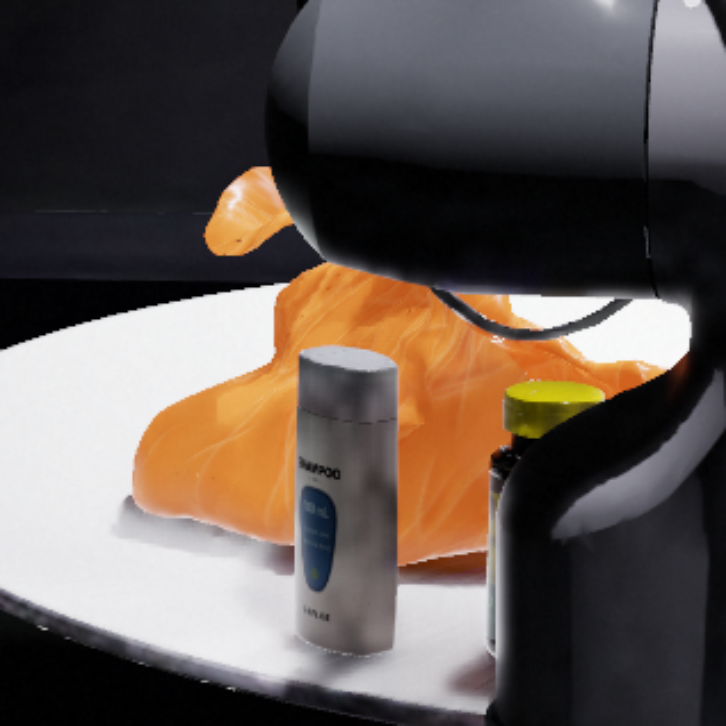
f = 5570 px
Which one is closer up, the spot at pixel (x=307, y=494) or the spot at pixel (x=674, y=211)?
The spot at pixel (x=674, y=211) is closest.

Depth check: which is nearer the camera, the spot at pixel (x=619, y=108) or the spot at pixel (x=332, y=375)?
The spot at pixel (x=619, y=108) is the nearer one.

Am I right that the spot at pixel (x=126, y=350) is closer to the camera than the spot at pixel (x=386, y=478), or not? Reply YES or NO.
NO.

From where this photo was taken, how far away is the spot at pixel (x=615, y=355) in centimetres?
Somewhere near 274 centimetres.

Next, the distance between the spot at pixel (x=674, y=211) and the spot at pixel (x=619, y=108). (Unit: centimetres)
Roughly 4 centimetres in a straight line.

